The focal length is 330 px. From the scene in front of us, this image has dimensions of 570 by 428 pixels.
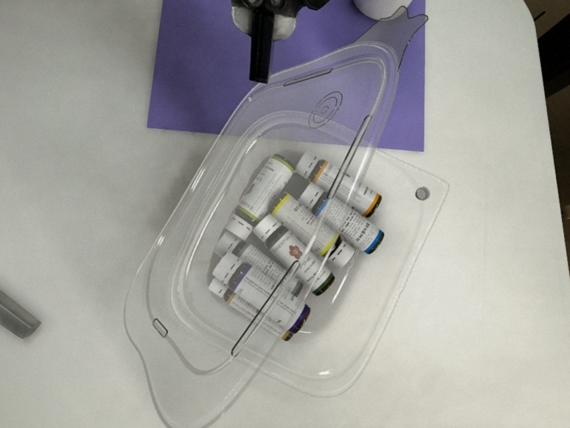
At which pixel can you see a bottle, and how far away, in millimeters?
[353, 223], 271 millimeters

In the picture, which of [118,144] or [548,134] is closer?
[118,144]

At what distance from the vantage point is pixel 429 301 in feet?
0.958

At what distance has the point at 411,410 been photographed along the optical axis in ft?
0.915

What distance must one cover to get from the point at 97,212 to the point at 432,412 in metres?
0.337

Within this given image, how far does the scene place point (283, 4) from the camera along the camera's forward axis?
0.548 feet

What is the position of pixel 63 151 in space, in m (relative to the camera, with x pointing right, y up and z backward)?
(-0.193, 0.055, -0.294)

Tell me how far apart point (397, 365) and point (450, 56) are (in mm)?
304

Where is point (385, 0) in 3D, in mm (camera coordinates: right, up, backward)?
(92, 195, -295)

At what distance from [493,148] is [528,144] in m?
0.038

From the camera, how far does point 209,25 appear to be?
315 millimetres

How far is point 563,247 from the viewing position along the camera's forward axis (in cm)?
30.6

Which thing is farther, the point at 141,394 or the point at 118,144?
the point at 118,144

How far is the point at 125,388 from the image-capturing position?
270 mm

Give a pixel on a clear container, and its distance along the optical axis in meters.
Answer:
(211, 313), 0.130 meters

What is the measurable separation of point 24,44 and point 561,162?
1.457m

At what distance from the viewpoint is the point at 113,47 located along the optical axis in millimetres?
309

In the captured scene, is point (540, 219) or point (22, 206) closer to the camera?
point (22, 206)

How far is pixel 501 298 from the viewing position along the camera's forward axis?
0.296 meters
